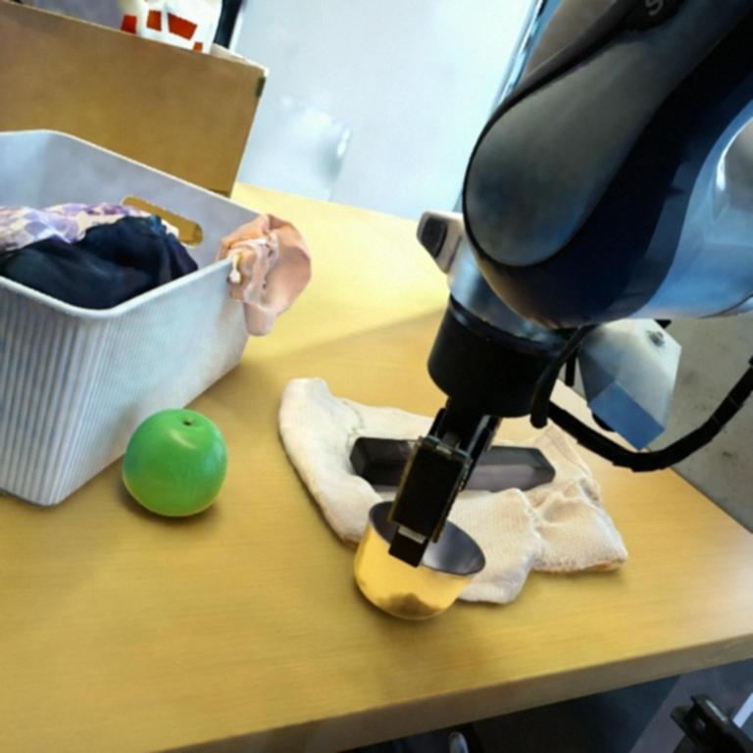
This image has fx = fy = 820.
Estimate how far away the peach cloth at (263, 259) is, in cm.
76.0
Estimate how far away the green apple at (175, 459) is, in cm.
61.3
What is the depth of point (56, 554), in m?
0.54
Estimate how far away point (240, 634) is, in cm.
53.6
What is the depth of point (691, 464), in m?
1.04
